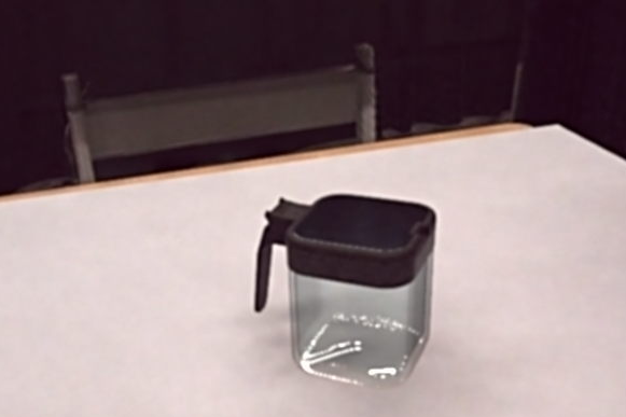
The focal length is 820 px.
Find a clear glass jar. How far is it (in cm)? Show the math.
Pixel: (378, 330)
Opposite edges: (337, 380), (349, 194)
Apparent size = sqrt((349 - 337)^2 + (380 - 194)^2) = 186 px
True size: about 11.1 cm
Distance from the camera = focal length * true size / apparent size = 820 * 11.1 / 186 = 48.9 cm
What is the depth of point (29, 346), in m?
0.531
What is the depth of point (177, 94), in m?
2.147
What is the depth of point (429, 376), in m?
0.481
